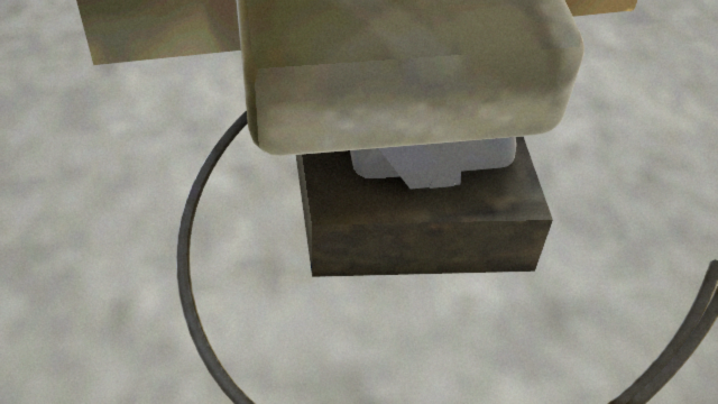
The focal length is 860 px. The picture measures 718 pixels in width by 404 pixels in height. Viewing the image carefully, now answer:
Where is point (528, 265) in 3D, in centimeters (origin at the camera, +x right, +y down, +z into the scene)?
(5.0, 1.9, 25.4)

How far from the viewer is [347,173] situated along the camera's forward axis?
245 mm

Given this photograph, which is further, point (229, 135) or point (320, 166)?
point (229, 135)

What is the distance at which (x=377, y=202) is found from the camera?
0.238 metres

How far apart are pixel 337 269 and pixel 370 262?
0.034 ft

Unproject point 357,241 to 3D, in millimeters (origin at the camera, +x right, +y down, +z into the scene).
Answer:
(0, 11, 240)

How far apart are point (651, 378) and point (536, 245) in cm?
4.7

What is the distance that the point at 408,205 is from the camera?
23.8cm

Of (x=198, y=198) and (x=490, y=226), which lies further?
(x=198, y=198)

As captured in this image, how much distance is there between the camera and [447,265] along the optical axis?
9.90 inches

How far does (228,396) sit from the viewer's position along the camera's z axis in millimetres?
222

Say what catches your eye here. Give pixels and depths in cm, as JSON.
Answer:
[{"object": "dark brown block", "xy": [352, 207], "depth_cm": 23.7}]

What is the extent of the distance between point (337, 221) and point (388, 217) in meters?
0.014

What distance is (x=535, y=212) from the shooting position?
0.239 meters

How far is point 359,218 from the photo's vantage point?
0.235m

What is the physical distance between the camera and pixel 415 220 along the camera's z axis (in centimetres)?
23.5
